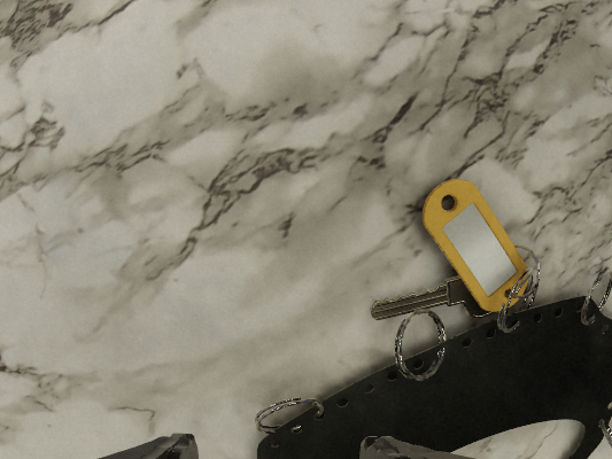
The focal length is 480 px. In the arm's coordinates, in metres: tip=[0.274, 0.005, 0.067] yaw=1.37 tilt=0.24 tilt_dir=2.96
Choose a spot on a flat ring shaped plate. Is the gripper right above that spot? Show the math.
Flat ring shaped plate: pixel (487, 395)
Where the gripper would land: (274, 318)
Offset right in the picture: about 0.079 m
Offset up in the picture: about -0.032 m
Picture right, in the arm's axes = (cos(yaw), sin(yaw)) = (cos(1.37), sin(1.37)) = (0.199, 0.980)
Picture up, in the arm's axes = (-sin(yaw), cos(yaw)) = (-0.980, 0.199)
Move = offset right * picture right + offset up * picture up = 0.079 * (0.199, 0.980) + (-0.032) * (-0.980, 0.199) = (0.047, 0.071) m
New position = tip + move = (0.274, 0.005) + (0.047, 0.071) = (0.321, 0.076) m
Distance to move = sqrt(0.047^2 + 0.071^2) = 0.085 m
Lined up (within 0.02 m)? 0.085 >= 0.02, so no
